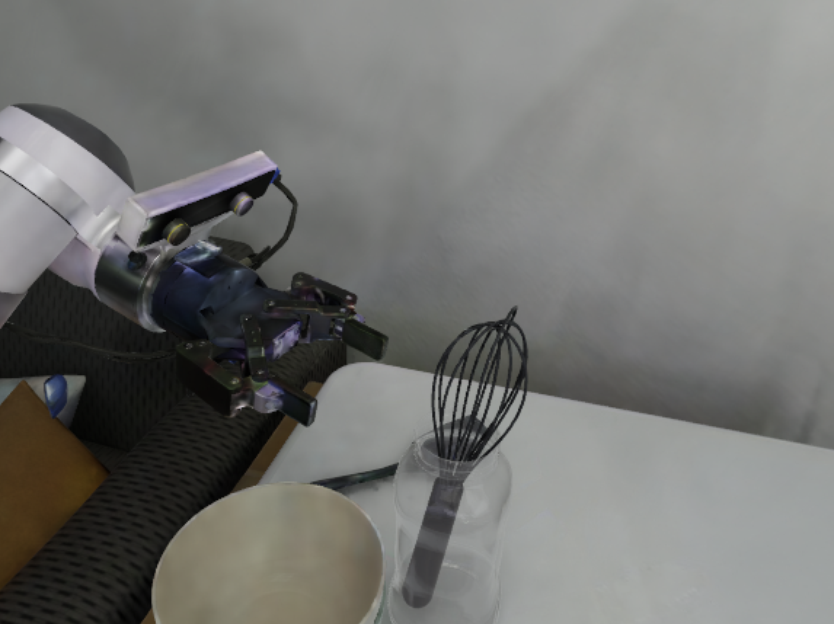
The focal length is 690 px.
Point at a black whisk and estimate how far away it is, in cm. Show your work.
Position in the image: (518, 383)
Opposite edges: (432, 384), (528, 384)
Span in the image = 528 - 432 = 96 px
Real span ≈ 6.0 cm
Distance from the camera = focal length × real span / span in the image = 690 × 6.0 / 96 = 43.1 cm
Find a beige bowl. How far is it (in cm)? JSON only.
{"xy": [306, 608], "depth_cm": 50.1}
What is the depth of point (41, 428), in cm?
82.1
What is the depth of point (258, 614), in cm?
49.5
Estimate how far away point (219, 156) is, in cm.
102.0
